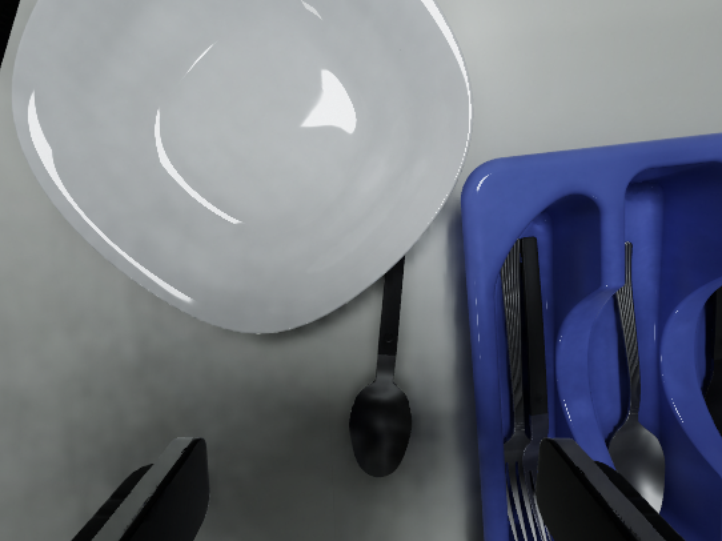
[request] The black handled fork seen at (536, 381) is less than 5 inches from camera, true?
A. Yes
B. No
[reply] B. No
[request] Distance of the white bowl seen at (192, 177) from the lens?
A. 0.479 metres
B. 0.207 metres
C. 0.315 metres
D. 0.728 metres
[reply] B. 0.207 metres
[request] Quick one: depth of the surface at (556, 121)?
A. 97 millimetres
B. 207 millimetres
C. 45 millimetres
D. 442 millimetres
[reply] B. 207 millimetres
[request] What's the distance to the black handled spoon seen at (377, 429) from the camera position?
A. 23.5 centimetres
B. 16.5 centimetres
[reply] A. 23.5 centimetres
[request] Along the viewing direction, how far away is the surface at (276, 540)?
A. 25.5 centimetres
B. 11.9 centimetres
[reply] A. 25.5 centimetres
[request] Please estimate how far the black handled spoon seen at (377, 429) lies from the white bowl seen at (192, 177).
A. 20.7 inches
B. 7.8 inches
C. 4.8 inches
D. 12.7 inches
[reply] B. 7.8 inches
